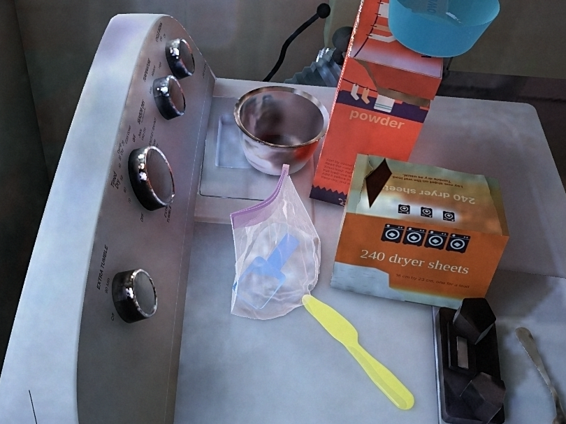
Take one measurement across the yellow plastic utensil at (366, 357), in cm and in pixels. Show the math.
Actual span ≈ 17.0 cm
Edges: (310, 296), (412, 407)
Span in pixels = √((412 − 310)² + (407 − 296)²) = 151 px
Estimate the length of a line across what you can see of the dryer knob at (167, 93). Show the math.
Actual span ≈ 5.0 cm
Edges: (162, 76), (175, 117)
Span in pixels = √((175 − 162)² + (117 − 76)²) = 43 px
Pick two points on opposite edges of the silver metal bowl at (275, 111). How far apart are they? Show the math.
Actual span ≈ 12.4 cm
Edges: (273, 85), (295, 171)
Span in pixels = √((295 − 273)² + (171 − 85)²) = 89 px
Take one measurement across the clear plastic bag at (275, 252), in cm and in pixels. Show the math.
Actual span ≈ 14.6 cm
Edges: (275, 189), (275, 317)
Span in pixels = 317 − 189 = 128 px
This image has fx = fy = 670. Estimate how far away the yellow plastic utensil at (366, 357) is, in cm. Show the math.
Distance from the camera = focal length × actual span / span in pixels = 670 × 17.0 / 151 = 75.4 cm
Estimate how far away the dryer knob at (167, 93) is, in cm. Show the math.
Distance from the camera = focal length × actual span / span in pixels = 670 × 5.0 / 43 = 77.9 cm
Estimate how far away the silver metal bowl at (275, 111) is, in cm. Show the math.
Distance from the camera = focal length × actual span / span in pixels = 670 × 12.4 / 89 = 93.3 cm
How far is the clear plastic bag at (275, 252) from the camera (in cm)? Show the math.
Distance from the camera = focal length × actual span / span in pixels = 670 × 14.6 / 128 = 76.4 cm
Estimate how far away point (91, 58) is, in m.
1.192
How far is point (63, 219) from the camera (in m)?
0.628
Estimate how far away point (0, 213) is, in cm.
112.0
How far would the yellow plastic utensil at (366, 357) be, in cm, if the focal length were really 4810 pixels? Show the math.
Distance from the camera = focal length × actual span / span in pixels = 4810 × 17.0 / 151 = 541.5 cm
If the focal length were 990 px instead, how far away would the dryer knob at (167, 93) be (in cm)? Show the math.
Distance from the camera = focal length × actual span / span in pixels = 990 × 5.0 / 43 = 115.1 cm
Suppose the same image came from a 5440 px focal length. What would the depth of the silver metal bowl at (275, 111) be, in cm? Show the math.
Distance from the camera = focal length × actual span / span in pixels = 5440 × 12.4 / 89 = 757.9 cm
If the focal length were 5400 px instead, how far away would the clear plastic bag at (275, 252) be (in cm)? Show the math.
Distance from the camera = focal length × actual span / span in pixels = 5400 × 14.6 / 128 = 615.9 cm
